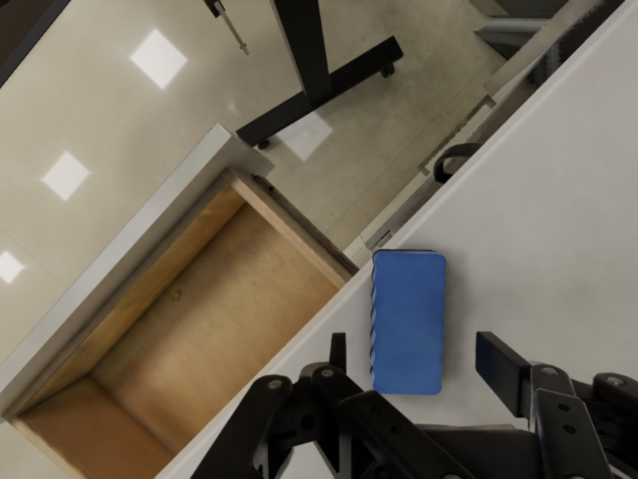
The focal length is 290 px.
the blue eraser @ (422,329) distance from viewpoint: 20 centimetres
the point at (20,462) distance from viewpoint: 131 centimetres
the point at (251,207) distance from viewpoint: 40 centimetres
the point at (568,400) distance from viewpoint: 8 centimetres
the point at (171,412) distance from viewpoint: 44 centimetres
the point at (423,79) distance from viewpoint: 101 centimetres
